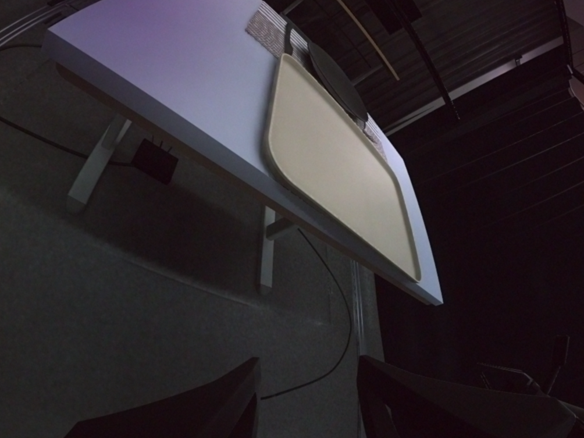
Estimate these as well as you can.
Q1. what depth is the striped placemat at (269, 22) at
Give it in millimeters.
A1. I'd say 427 mm.

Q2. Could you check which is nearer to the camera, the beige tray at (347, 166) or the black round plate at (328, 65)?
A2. Looks like the beige tray.

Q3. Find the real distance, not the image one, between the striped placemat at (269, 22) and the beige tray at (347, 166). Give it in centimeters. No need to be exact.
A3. They're about 32 cm apart.

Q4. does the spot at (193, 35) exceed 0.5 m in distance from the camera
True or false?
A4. False.

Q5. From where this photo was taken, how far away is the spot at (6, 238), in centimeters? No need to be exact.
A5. Maybe 41 cm.

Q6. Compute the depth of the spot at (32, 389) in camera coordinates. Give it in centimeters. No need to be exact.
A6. It's roughly 33 cm from the lens.

